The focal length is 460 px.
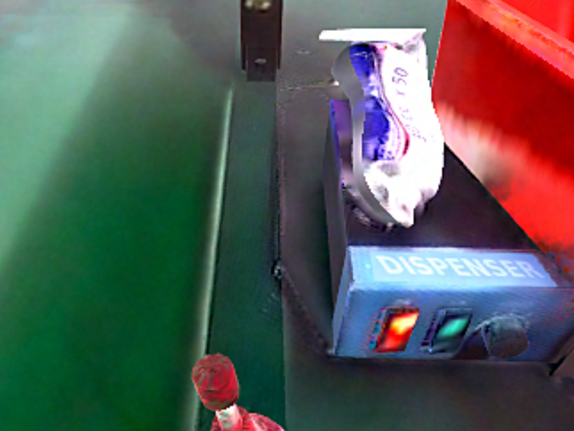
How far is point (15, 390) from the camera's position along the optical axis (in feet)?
0.761

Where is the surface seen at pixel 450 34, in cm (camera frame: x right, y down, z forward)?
(8.9, -9.8, 28.3)

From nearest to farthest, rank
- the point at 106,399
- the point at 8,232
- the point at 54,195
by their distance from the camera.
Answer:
the point at 106,399
the point at 8,232
the point at 54,195

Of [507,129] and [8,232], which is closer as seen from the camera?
[507,129]

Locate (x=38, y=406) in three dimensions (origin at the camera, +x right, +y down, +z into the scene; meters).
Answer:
(-0.135, 0.103, 0.226)

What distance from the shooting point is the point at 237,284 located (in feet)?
0.971

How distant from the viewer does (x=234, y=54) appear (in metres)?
0.586

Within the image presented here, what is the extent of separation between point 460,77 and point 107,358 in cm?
25.6

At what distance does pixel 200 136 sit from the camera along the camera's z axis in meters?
0.441

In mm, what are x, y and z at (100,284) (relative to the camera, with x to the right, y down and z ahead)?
(-126, 47, 295)

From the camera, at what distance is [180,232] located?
0.338 meters

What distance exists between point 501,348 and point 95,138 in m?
0.378

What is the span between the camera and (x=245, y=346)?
10.19 inches

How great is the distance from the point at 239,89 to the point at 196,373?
457mm

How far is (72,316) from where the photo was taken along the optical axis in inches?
10.76

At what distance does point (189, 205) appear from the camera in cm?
36.2

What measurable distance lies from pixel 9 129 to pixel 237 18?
360 millimetres

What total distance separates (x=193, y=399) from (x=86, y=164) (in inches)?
9.89

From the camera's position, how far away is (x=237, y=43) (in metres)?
0.601

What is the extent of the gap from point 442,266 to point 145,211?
0.230m

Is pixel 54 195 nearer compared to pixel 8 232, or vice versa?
pixel 8 232

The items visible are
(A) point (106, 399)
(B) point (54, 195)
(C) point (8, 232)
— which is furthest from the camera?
(B) point (54, 195)

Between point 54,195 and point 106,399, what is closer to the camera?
point 106,399
